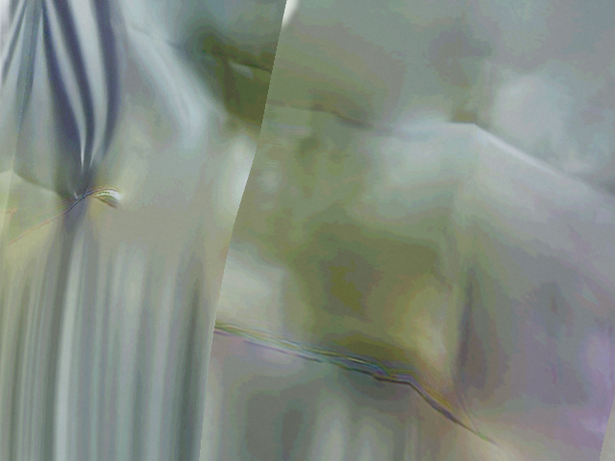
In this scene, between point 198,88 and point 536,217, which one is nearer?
point 536,217

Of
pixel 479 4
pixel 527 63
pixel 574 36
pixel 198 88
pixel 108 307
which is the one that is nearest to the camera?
pixel 574 36

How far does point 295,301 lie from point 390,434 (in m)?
0.245

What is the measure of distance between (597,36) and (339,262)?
0.483 meters

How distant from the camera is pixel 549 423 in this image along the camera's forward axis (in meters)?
1.400

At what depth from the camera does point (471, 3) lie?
5.211 ft

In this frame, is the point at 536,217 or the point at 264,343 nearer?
the point at 536,217

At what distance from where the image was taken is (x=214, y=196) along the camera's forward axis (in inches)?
76.97

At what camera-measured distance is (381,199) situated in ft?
5.261

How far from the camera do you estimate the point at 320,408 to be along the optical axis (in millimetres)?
1670

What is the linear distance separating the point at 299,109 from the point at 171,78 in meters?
0.485

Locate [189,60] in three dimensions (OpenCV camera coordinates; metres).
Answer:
(-0.204, -0.294, 1.963)

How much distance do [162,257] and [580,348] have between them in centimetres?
91.3

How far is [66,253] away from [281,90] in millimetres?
799

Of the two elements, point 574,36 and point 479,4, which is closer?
point 574,36

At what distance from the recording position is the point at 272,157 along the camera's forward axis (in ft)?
5.302

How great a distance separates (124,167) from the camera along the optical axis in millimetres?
2105

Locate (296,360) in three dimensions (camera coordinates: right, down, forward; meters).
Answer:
(-0.016, 0.190, 1.653)

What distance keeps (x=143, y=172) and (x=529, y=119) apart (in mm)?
845

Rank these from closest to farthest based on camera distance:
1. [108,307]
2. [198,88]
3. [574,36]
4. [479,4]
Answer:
1. [574,36]
2. [479,4]
3. [198,88]
4. [108,307]

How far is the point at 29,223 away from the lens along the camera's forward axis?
2.343m

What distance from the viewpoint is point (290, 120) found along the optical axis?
5.269 ft

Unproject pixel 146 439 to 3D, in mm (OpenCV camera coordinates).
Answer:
(-306, 398, 2157)
